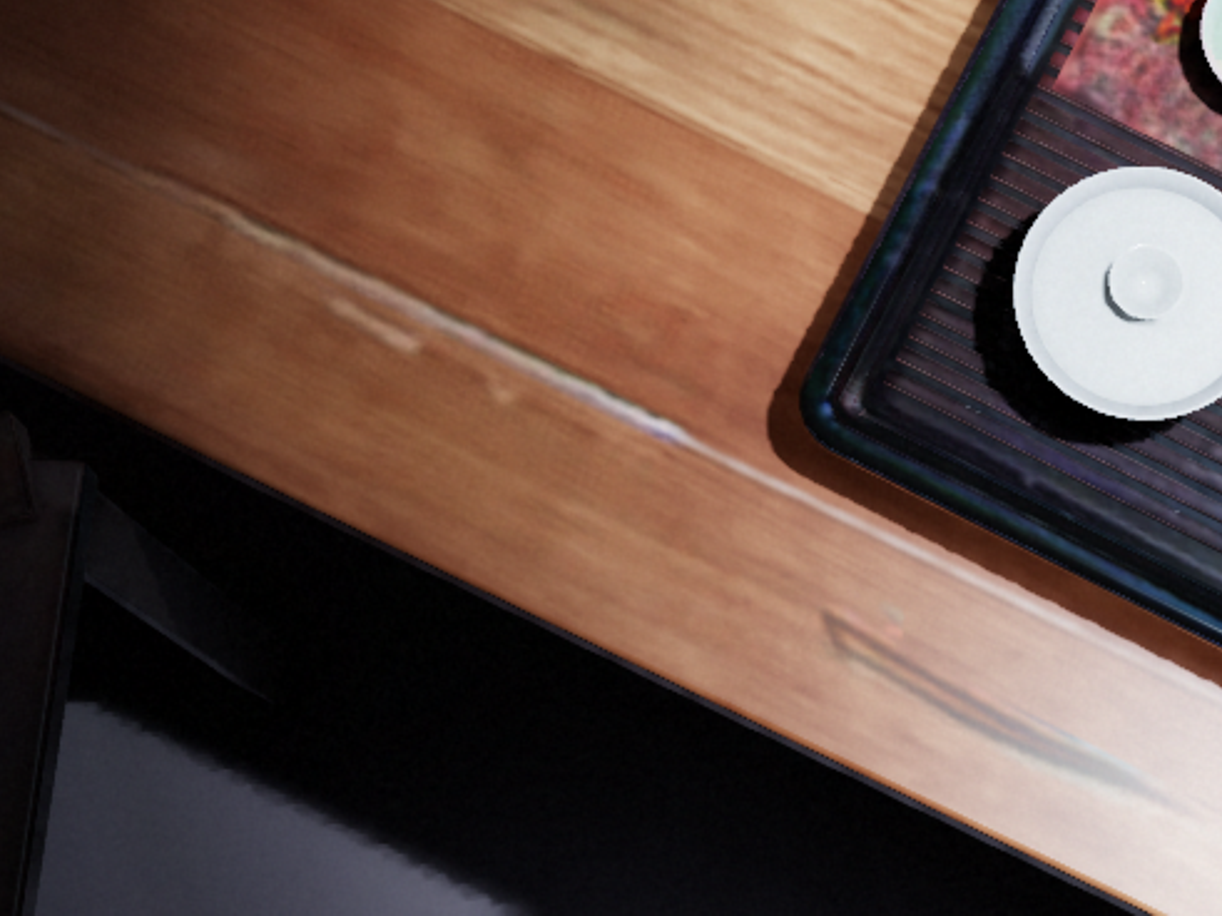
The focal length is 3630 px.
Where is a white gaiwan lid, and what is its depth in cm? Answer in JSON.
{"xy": [1108, 314], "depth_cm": 123.5}
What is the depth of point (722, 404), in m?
1.343
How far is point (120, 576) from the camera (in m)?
1.543
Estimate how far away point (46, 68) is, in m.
1.375
